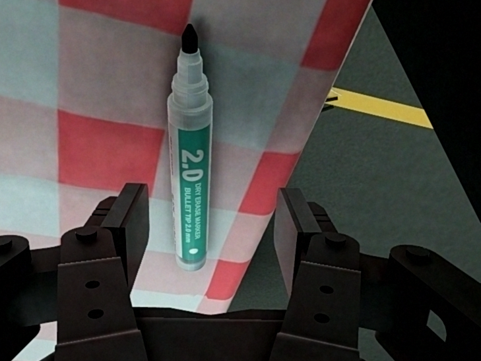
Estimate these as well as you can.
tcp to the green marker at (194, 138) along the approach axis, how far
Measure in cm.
roughly 2.1cm
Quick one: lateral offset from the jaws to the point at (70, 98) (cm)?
left: 5.3cm
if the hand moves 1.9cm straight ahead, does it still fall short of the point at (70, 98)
yes
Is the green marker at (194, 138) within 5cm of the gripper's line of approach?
yes
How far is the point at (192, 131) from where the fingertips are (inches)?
roughly 1.3in
